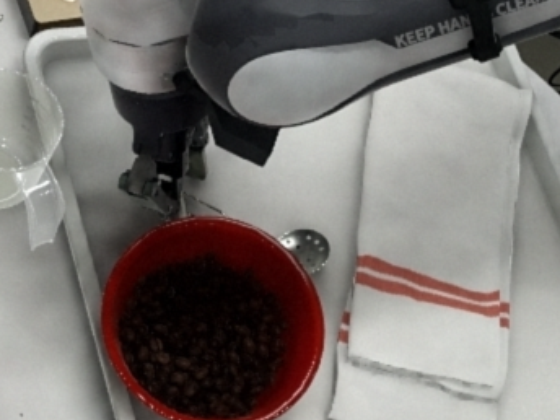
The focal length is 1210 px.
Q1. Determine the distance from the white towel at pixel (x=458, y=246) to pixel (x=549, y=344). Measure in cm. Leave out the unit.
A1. 11.3

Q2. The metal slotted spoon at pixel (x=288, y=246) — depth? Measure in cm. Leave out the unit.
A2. 97.5

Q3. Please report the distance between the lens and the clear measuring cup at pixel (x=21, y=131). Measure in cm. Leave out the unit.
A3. 93.6

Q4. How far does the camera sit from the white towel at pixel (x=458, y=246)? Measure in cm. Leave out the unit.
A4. 101.3

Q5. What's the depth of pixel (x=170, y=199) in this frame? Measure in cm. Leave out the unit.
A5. 89.6

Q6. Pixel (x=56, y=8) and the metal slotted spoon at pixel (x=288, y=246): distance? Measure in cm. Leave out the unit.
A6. 26.7

